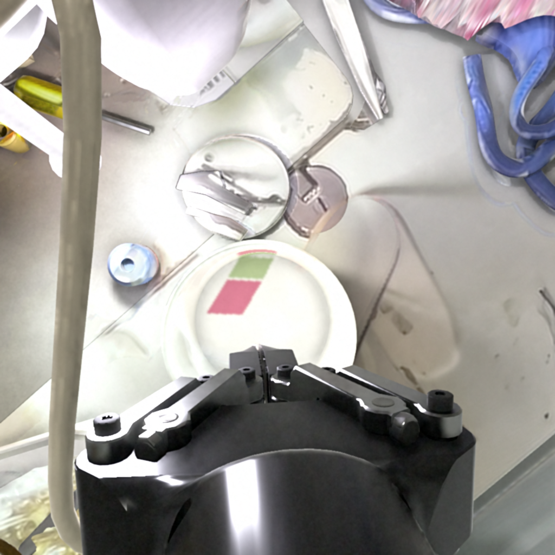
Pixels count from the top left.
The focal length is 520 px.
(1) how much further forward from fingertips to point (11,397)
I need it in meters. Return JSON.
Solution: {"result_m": 0.097}
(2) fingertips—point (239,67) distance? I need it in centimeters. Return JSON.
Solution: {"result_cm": 18.2}
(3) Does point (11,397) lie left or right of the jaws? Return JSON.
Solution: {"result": "left"}
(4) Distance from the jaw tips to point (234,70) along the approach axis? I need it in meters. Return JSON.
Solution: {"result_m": 0.109}
